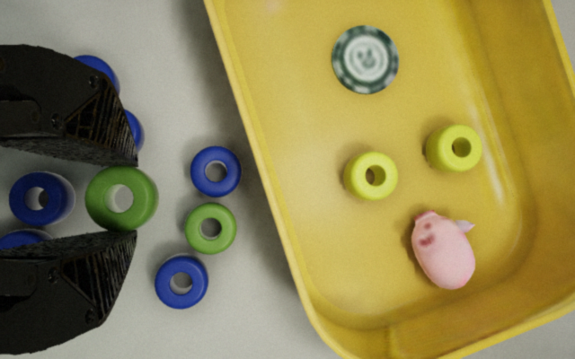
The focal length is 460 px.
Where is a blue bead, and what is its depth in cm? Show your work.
Pixel: (180, 265)
Edges: (181, 253), (181, 309)
Size in pixels = 309 − 253 = 56 px
True size ≈ 2.9 cm
Distance from the camera = focal length × true size ÷ size in pixels = 460 × 2.9 ÷ 56 = 23.8 cm
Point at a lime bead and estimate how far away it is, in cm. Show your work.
Pixel: (470, 151)
Edges: (454, 123), (454, 173)
Size in pixels = 173 − 123 = 50 px
True size ≈ 2.8 cm
Distance from the camera = focal length × true size ÷ size in pixels = 460 × 2.8 ÷ 50 = 25.8 cm
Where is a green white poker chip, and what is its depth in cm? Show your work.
Pixel: (367, 48)
Edges: (340, 35), (389, 84)
Size in pixels = √((389 − 340)² + (84 − 35)²) = 69 px
True size ≈ 4.1 cm
Distance from the camera = focal length × true size ÷ size in pixels = 460 × 4.1 ÷ 69 = 27.3 cm
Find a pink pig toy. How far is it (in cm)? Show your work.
Pixel: (441, 241)
Edges: (443, 216), (443, 288)
Size in pixels = 288 − 216 = 72 px
True size ≈ 4.0 cm
Distance from the camera = focal length × true size ÷ size in pixels = 460 × 4.0 ÷ 72 = 25.6 cm
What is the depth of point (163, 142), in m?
0.258
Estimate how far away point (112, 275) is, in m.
0.162
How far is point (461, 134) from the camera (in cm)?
26.0
